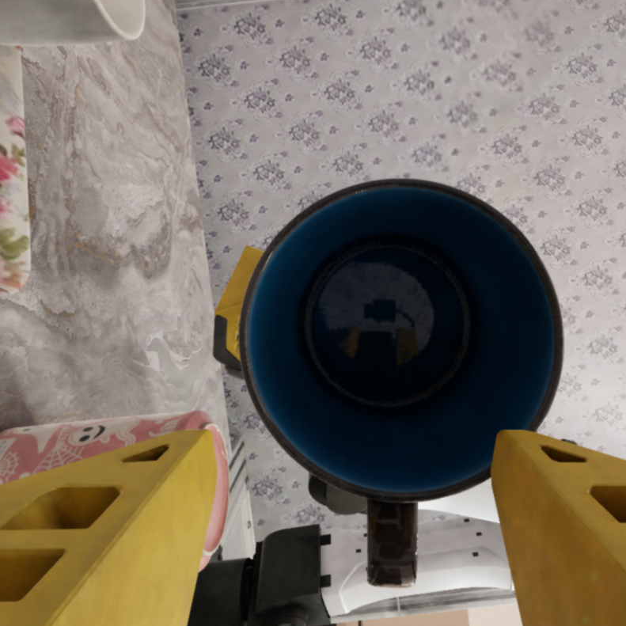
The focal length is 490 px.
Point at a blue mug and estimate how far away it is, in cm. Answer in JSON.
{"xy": [381, 350], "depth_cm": 21.1}
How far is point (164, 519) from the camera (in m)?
0.067
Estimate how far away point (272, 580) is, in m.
0.460
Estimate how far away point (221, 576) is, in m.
0.484
